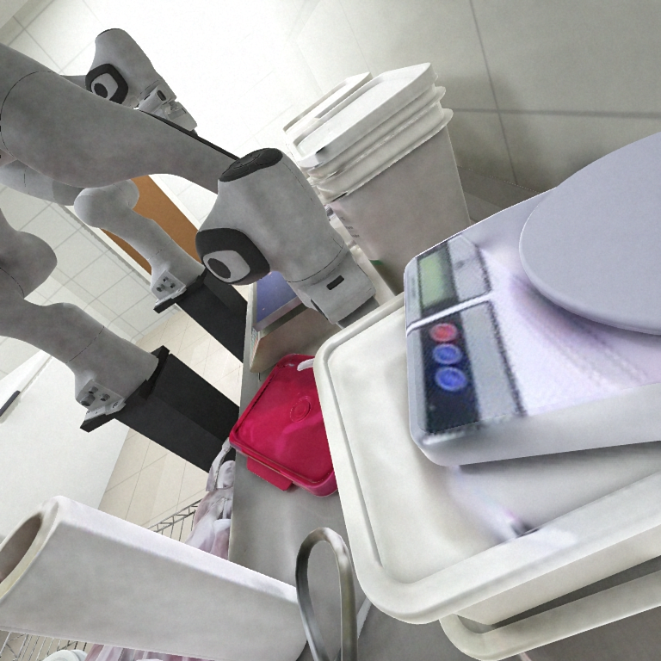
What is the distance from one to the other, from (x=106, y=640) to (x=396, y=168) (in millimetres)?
591

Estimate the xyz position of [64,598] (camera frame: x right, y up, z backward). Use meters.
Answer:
(-0.168, -0.170, -0.215)

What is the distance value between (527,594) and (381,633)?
0.746 feet

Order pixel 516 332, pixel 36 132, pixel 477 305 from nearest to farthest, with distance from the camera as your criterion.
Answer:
pixel 516 332, pixel 477 305, pixel 36 132

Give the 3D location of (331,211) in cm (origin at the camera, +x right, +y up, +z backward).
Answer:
(0.5, 44.1, -125.6)

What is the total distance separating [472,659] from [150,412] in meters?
0.767

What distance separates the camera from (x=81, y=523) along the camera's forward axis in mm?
235

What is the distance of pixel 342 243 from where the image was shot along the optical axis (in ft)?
1.321

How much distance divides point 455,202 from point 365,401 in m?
0.463

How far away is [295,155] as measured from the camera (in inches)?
21.73

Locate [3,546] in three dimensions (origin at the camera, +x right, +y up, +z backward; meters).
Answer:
(-0.228, -0.151, -0.237)

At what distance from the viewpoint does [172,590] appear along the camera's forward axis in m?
0.265

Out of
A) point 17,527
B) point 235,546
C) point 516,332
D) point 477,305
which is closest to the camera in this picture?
point 516,332

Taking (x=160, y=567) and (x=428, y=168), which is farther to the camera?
(x=428, y=168)

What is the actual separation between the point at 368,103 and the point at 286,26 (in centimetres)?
143.7

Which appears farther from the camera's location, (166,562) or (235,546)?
(235,546)

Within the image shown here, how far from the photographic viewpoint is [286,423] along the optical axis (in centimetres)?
58.8

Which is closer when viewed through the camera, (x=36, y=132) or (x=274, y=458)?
(x=36, y=132)

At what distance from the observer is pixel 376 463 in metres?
0.188

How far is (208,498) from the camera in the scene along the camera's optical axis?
68.8 cm

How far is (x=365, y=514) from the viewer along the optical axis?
0.170 m

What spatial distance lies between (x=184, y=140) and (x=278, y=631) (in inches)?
22.51

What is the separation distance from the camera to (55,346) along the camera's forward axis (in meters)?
0.694
